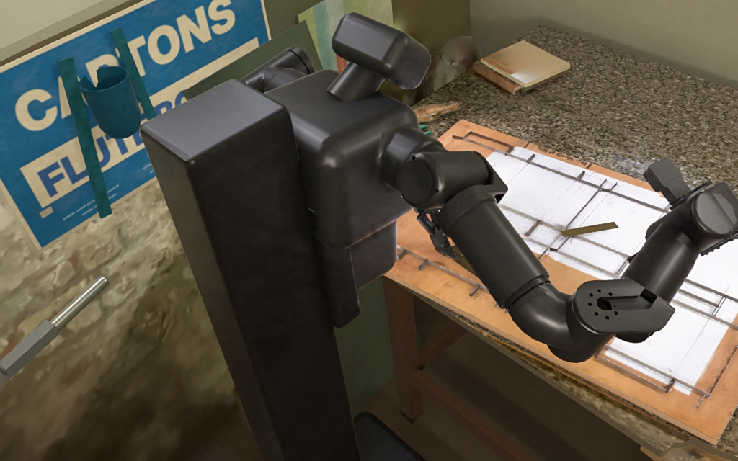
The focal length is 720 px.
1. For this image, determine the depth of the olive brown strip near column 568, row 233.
About 1.62 metres.
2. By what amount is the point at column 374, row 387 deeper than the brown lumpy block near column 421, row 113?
About 0.55 metres further away.
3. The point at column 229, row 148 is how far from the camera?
It's about 1.00 metres away.
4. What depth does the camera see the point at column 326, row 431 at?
About 1.51 metres from the camera.
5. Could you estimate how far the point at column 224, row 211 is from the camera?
About 1.04 metres from the camera.
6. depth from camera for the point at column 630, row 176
It's roughly 1.75 metres from the lens.
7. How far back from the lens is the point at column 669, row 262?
1.04 metres.
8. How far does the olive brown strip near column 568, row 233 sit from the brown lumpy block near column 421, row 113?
Around 0.61 metres, point to point.
